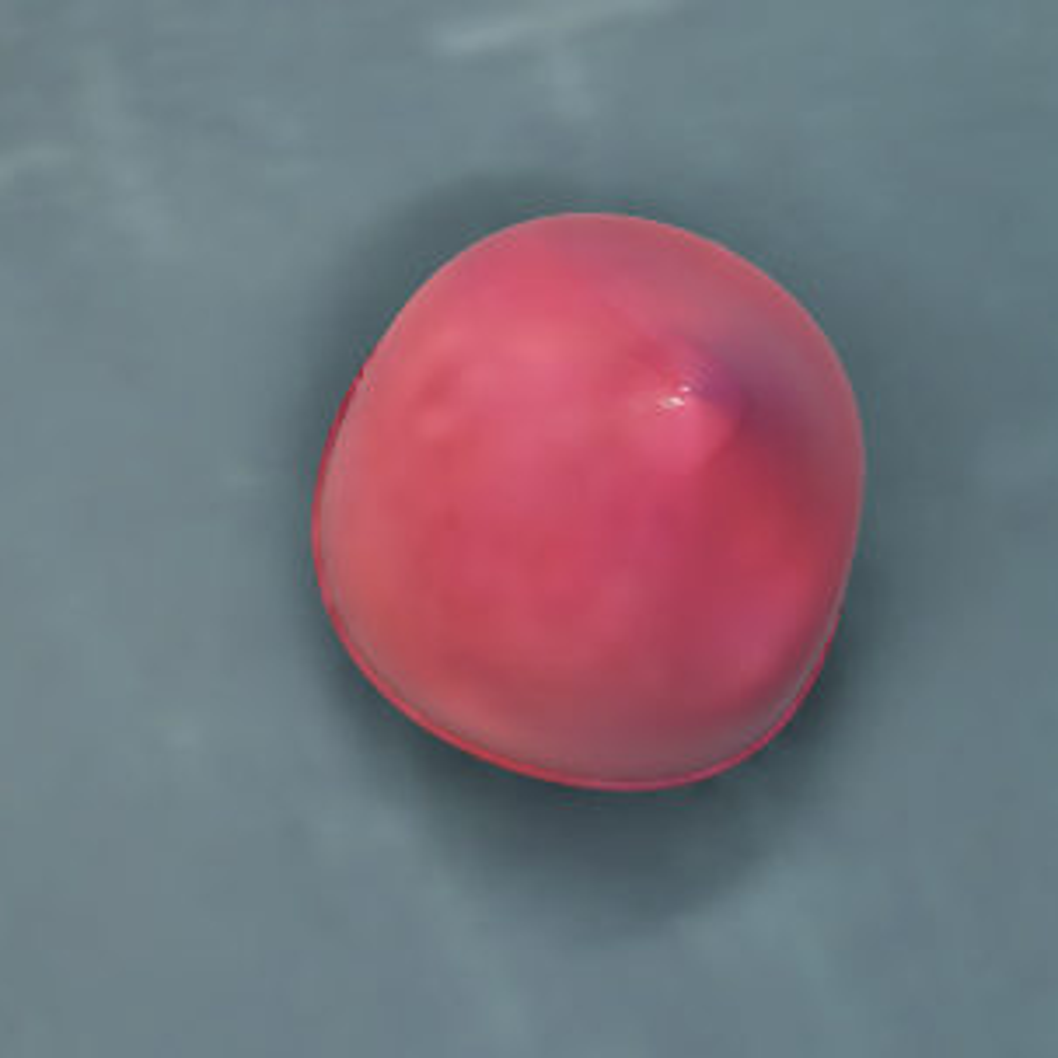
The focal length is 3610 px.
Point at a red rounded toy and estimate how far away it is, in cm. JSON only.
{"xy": [609, 501], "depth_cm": 23.6}
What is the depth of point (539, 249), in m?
0.25
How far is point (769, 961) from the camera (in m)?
0.28
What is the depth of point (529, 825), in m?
0.28
